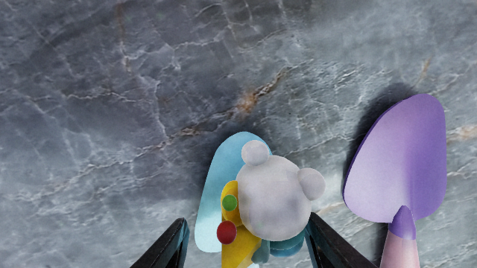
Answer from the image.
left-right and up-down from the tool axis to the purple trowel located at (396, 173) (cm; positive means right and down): (10.5, -2.4)
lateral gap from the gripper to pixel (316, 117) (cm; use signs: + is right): 5.2
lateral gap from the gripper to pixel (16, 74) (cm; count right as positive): -15.3
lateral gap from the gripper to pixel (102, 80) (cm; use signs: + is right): -9.6
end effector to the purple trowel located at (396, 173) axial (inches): 0.8
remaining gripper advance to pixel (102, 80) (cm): 4.4
